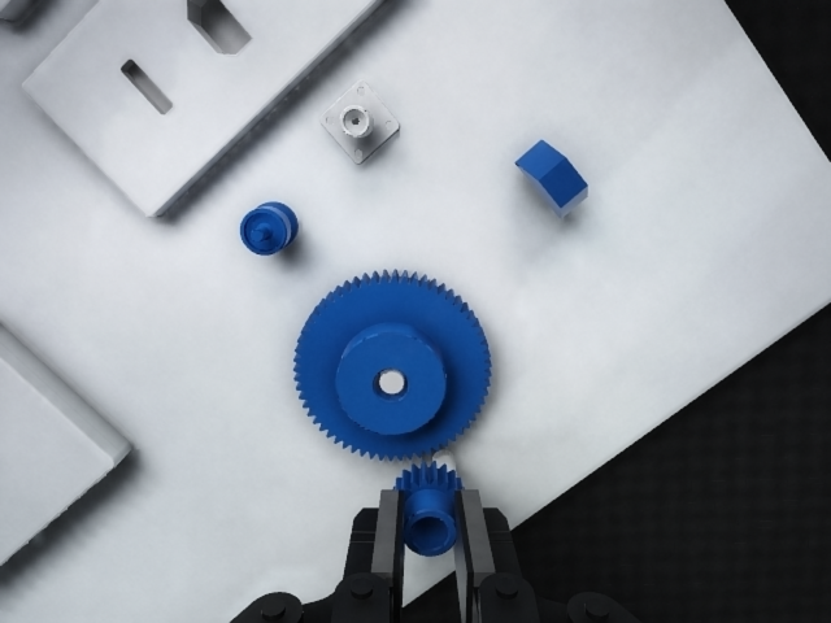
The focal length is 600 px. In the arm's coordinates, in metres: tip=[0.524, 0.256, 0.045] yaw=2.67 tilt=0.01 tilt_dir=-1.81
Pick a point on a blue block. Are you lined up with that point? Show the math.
Blue block: at (551, 168)
Going straight down, the gripper lands at: (427, 458)
Error right in the image ≈ 0.032 m
Error up in the image ≈ 0.100 m
Image right, in the arm's axes = (cos(yaw), sin(yaw)) = (cos(2.67), sin(2.67)) = (-0.891, 0.454)
Image up, in the arm's axes = (-sin(yaw), cos(yaw)) = (-0.454, -0.891)
Move = error right × image right + error up × image up = 0.032 × (-0.891, 0.454) + 0.100 × (-0.454, -0.891) = (-0.074, -0.075) m
Goal = tip + move = (0.524, 0.256) + (-0.074, -0.075) = (0.450, 0.181) m
Length of the move = √((-0.074)² + (-0.075)²) = 0.105 m
Lined up (within 0.02 m)? 0.105 ≥ 0.02, so no
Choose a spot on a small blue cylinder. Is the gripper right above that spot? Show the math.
Small blue cylinder: at (264, 231)
Going straight down, the gripper lands at: (427, 458)
Error right in the image ≈ -0.045 m
Error up in the image ≈ 0.082 m
Image right, in the arm's axes = (cos(yaw), sin(yaw)) = (cos(2.67), sin(2.67)) = (-0.891, 0.454)
Image up, in the arm's axes = (-sin(yaw), cos(yaw)) = (-0.454, -0.891)
Move = error right × image right + error up × image up = -0.045 × (-0.891, 0.454) + 0.082 × (-0.454, -0.891) = (0.003, -0.093) m
Goal = tip + move = (0.524, 0.256) + (0.003, -0.093) = (0.527, 0.163) m
Length of the move = √(0.003² + (-0.093)²) = 0.093 m
Lined up (within 0.02 m)? 0.093 ≥ 0.02, so no
